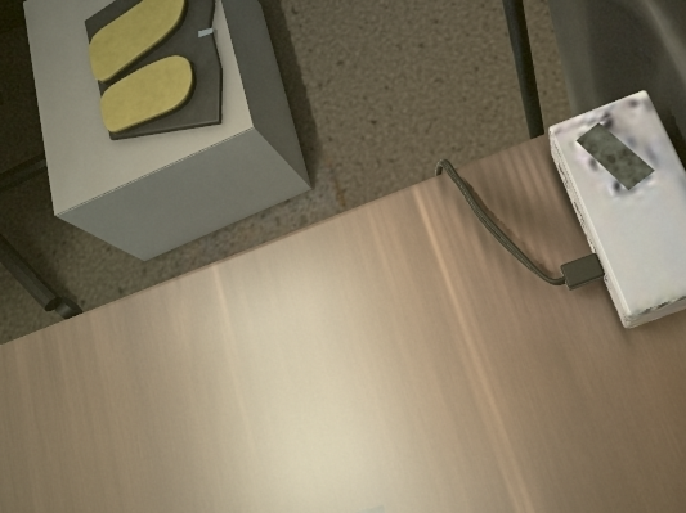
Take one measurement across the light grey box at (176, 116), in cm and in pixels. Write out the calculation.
True span ≈ 45.9 cm
Edges: (42, 137), (286, 100)
Span in the image = √((286 − 42)² + (137 − 100)²) = 247 px
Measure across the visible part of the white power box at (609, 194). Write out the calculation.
True span ≈ 14.7 cm
Edges: (572, 117), (667, 314)
Span in the image = √((667 − 572)² + (314 − 117)²) = 219 px
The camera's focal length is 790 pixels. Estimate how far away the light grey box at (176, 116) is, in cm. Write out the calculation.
Distance = focal length × true span / span in the image = 790 × 45.9 / 247 = 146.8 cm
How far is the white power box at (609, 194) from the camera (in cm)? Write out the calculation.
Distance = focal length × true span / span in the image = 790 × 14.7 / 219 = 53.0 cm
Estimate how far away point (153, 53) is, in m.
1.398
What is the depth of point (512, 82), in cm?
156.9
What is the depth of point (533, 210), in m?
0.574
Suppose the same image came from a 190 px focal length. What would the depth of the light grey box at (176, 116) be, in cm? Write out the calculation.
Distance = focal length × true span / span in the image = 190 × 45.9 / 247 = 35.3 cm
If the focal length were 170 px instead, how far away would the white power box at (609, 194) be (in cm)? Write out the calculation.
Distance = focal length × true span / span in the image = 170 × 14.7 / 219 = 11.4 cm
